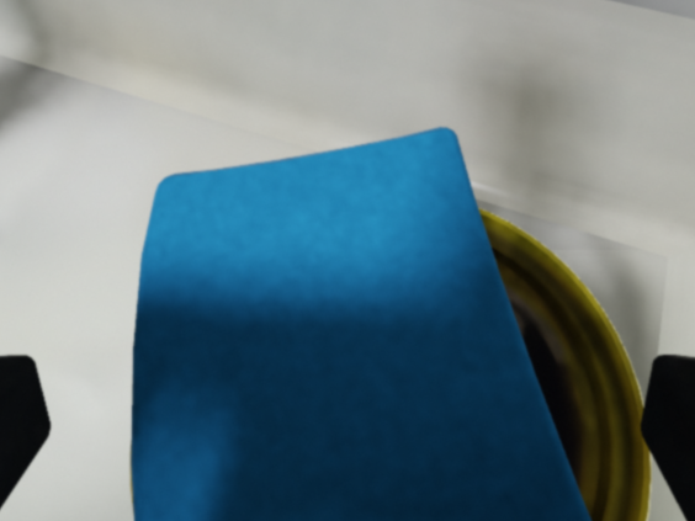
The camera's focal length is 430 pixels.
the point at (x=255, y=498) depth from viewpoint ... 2.8 in
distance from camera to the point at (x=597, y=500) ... 3.6 in
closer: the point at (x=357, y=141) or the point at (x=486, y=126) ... the point at (x=486, y=126)
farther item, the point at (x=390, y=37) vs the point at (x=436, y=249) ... the point at (x=390, y=37)
